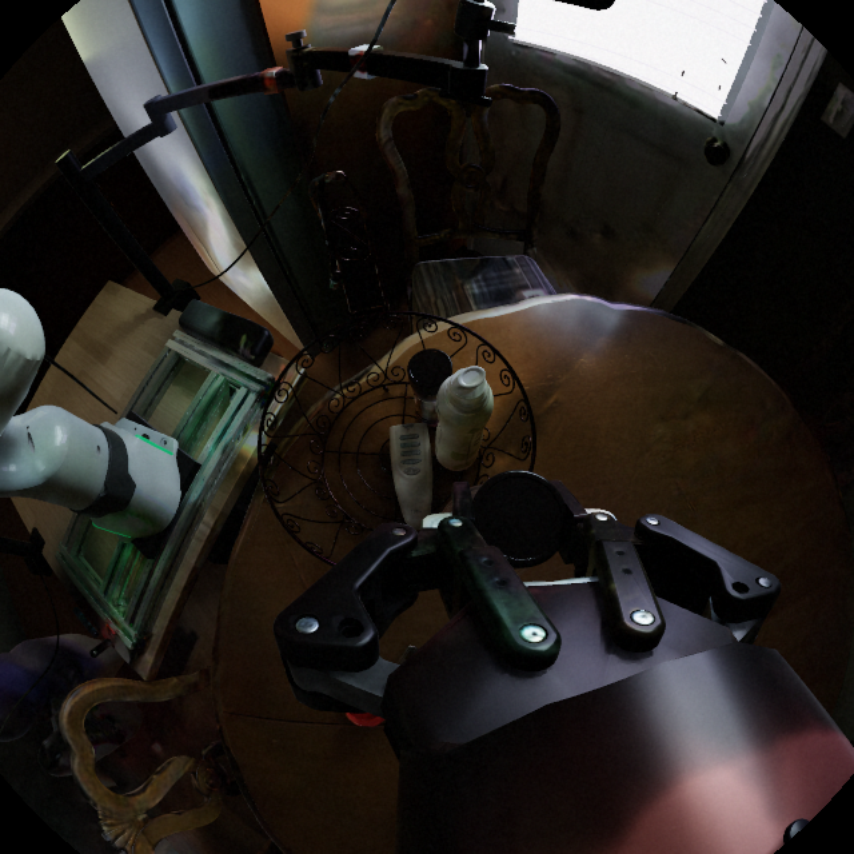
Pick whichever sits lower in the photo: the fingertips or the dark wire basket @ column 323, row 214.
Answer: the fingertips
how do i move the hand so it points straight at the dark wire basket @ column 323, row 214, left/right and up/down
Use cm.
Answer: left 8.8, up 13.5
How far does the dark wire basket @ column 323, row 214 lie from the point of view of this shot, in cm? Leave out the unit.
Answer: 16.2
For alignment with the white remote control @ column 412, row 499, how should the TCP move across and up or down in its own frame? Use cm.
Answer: left 5.9, down 11.7
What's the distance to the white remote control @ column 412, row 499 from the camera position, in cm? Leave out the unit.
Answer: 44.2
